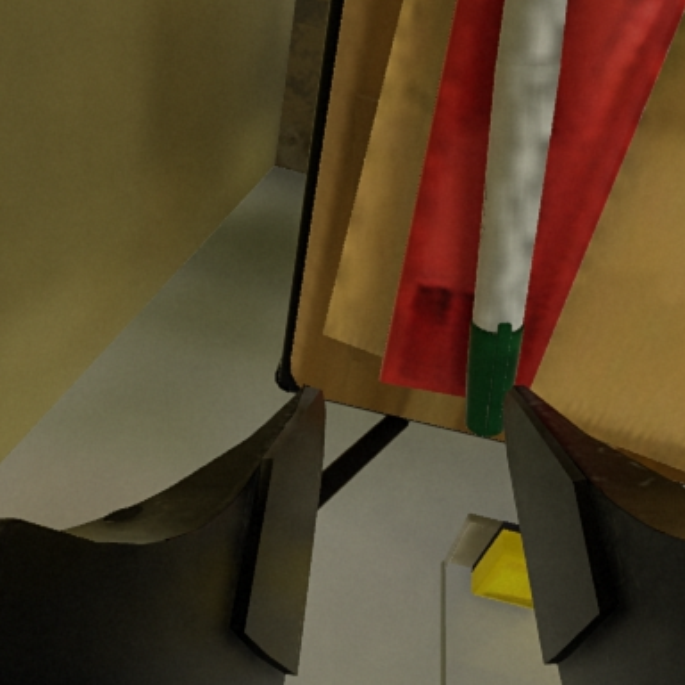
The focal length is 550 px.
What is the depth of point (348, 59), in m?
0.235
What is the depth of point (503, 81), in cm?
13.8
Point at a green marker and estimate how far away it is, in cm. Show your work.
Location: (534, 74)
Edges: (489, 135), (549, 143)
Apparent size = sqrt((549 - 489)^2 + (143 - 135)^2) = 61 px
Actual size ≈ 1.6 cm
Distance from the camera = focal length * actual size / apparent size = 550 * 1.6 / 61 = 14.4 cm
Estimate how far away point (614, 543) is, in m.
0.079
